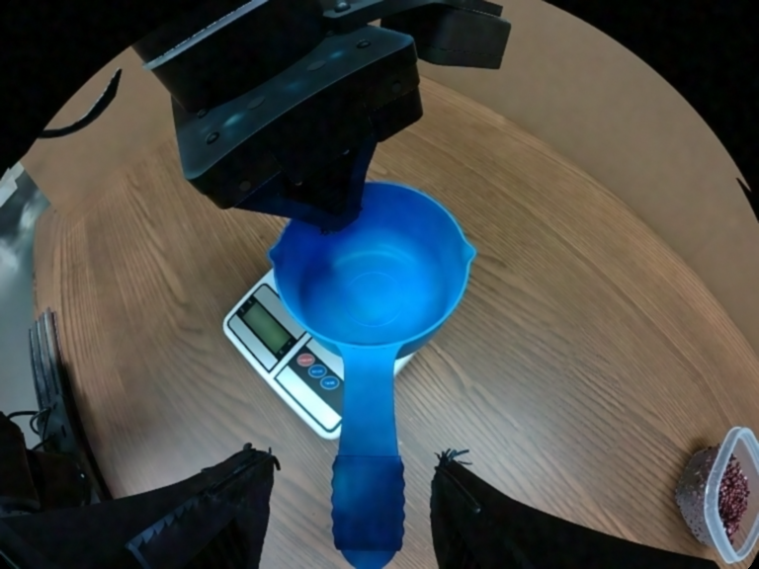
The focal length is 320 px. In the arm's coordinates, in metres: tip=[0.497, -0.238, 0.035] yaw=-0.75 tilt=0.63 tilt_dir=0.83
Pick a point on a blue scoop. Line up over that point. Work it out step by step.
Blue scoop: pixel (358, 301)
Where the gripper would land: (356, 470)
Gap right in the image ~ -0.004 m
Gap up in the image ~ 0.086 m
Image right, in the arm's axes = (cos(yaw), sin(yaw)) = (cos(-0.75), sin(-0.75)) = (0.732, -0.682)
Image up, in the arm's axes = (-sin(yaw), cos(yaw)) = (0.682, 0.732)
Move = gap right * image right + gap up * image up = -0.004 * (0.732, -0.682) + 0.086 * (0.682, 0.732) = (0.056, 0.066) m
Goal = tip + move = (0.497, -0.238) + (0.056, 0.066) = (0.553, -0.172) m
Length of the move = sqrt(0.056**2 + 0.066**2) = 0.087 m
Lined up to begin with (within 0.02 m)? 0.087 >= 0.02, so no
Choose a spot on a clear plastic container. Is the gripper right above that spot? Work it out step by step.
Clear plastic container: pixel (695, 461)
Where the gripper would land: (356, 470)
Gap right in the image ~ 0.358 m
Gap up in the image ~ -0.074 m (measured in the arm's xy plane; from this camera angle, the point appears above the landing spot)
Image right, in the arm's axes = (cos(yaw), sin(yaw)) = (cos(-0.75), sin(-0.75)) = (0.732, -0.682)
Image up, in the arm's axes = (-sin(yaw), cos(yaw)) = (0.682, 0.732)
Move = gap right * image right + gap up * image up = 0.358 * (0.732, -0.682) + (-0.074) * (0.682, 0.732) = (0.212, -0.298) m
Goal = tip + move = (0.497, -0.238) + (0.212, -0.298) = (0.709, -0.536) m
Length of the move = sqrt(0.212**2 + (-0.298)**2) = 0.366 m
Lined up (within 0.02 m)? 0.366 >= 0.02, so no
